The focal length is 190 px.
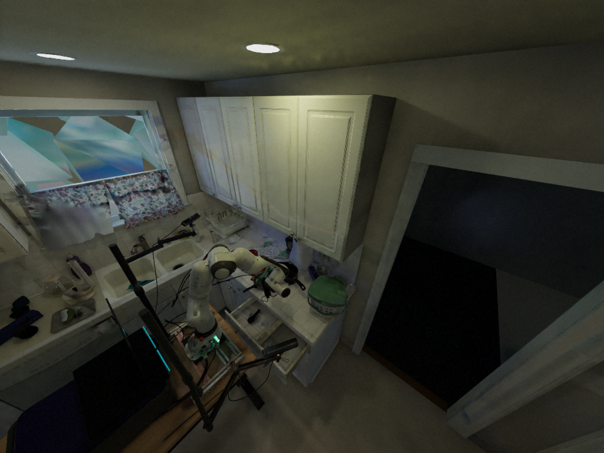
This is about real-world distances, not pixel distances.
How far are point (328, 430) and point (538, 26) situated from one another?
97.78 inches

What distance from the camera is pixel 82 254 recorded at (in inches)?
66.30

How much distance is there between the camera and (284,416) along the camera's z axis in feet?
5.393

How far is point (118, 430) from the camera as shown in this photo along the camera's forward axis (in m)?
0.830

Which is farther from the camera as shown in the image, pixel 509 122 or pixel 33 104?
pixel 33 104

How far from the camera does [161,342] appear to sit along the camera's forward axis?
740mm

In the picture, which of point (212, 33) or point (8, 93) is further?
point (8, 93)

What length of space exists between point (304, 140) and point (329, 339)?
169.7cm

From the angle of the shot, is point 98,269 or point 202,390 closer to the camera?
point 202,390

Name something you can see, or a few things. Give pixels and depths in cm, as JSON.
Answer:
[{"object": "cabinet door", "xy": [217, 143], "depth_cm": 163.1}, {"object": "transparent container", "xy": [52, 284], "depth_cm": 150.7}]

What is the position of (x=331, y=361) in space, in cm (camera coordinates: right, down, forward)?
(30.5, 141.5, 200.2)

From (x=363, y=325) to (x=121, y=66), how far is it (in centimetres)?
264.0

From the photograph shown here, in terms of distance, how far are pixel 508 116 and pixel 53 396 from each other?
2.326 meters

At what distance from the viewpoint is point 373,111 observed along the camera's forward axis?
0.829 m

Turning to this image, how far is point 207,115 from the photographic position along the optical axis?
1.570 meters

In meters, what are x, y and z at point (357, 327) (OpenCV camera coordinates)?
(0.550, 1.009, 1.911)

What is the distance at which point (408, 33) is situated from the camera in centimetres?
57.4

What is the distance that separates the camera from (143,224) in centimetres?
195.2
